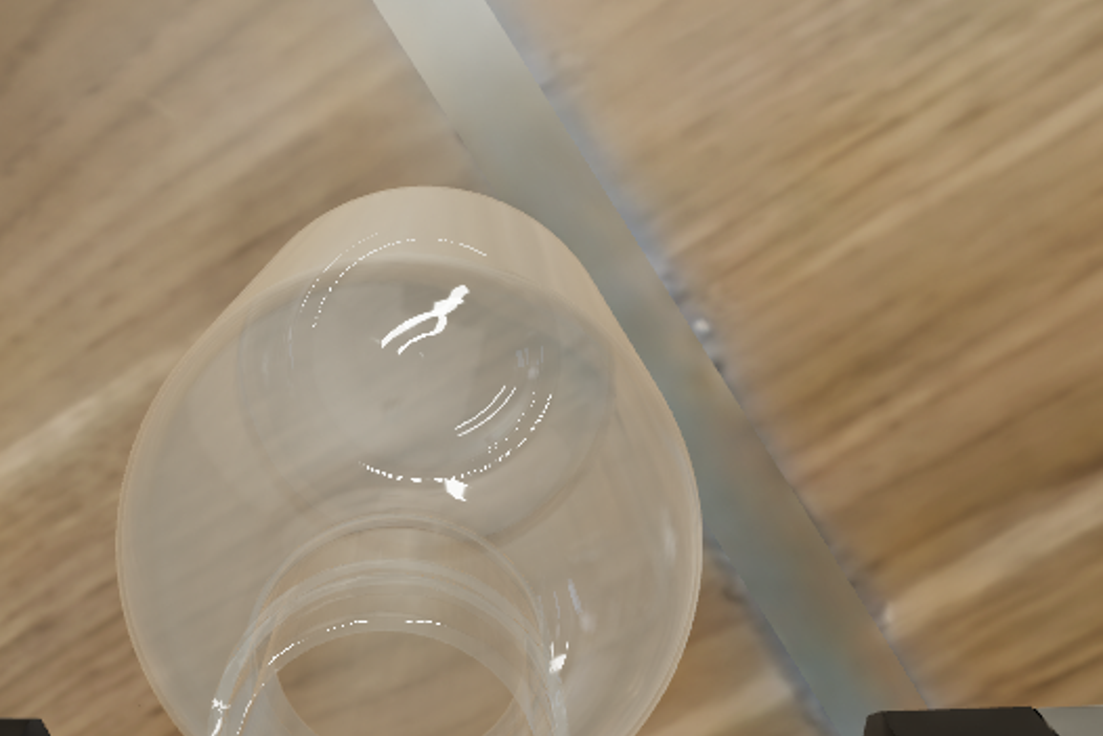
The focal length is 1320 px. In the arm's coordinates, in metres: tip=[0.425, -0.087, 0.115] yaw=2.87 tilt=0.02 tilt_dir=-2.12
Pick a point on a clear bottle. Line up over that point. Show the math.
Clear bottle: at (317, 439)
Spot straight below the gripper: (455, 354)
Offset right in the image ~ -0.012 m
Offset up in the image ~ 0.016 m, after correcting for the viewing angle (in raw pixels, the point is below the landing spot)
Image right, in the arm's axes = (cos(yaw), sin(yaw)) = (cos(2.87), sin(2.87)) = (-0.963, 0.268)
Image up, in the arm's axes = (-sin(yaw), cos(yaw)) = (-0.268, -0.963)
Move = offset right * image right + offset up * image up = -0.012 * (-0.963, 0.268) + 0.016 * (-0.268, -0.963) = (0.007, -0.019) m
Target = tip + move = (0.425, -0.087) + (0.007, -0.019) = (0.432, -0.106) m
Distance to move = sqrt(0.007**2 + (-0.019)**2) = 0.02025 m
Lined up to begin with (within 0.02 m)? 0.02025 >= 0.02, so no
